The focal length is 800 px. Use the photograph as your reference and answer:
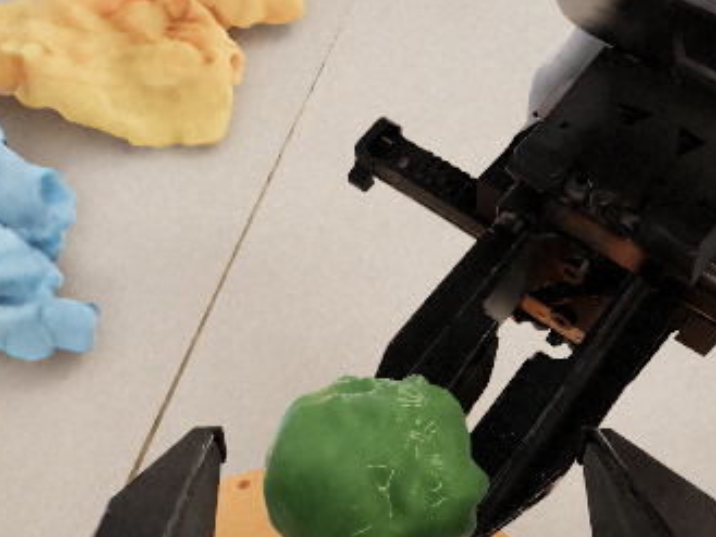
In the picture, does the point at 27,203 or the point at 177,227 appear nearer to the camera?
the point at 27,203

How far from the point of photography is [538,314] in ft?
0.574

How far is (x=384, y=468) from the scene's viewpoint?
0.090 metres

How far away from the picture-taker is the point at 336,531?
0.090 m

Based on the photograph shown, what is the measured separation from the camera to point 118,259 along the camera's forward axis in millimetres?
564

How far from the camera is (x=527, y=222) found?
14.7cm

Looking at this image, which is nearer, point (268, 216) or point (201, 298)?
point (201, 298)

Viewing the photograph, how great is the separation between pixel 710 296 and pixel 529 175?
0.123ft

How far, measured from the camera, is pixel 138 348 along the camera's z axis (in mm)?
522

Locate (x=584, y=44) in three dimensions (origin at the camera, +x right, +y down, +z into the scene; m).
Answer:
(0.043, -0.043, 0.152)

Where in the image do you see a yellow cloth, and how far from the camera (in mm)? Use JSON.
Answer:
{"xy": [88, 51], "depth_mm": 610}

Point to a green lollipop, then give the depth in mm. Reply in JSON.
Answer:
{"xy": [355, 451], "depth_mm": 91}

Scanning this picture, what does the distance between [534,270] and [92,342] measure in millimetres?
405

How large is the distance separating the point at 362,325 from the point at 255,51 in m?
0.297

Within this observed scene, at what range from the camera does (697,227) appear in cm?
12.4

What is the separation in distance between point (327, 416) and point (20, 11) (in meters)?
0.673

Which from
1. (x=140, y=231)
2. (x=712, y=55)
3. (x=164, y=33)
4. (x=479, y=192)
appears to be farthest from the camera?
(x=164, y=33)

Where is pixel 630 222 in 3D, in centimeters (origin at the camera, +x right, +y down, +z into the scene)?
(4.4, -0.7, 12.9)

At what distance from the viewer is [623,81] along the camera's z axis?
0.139m
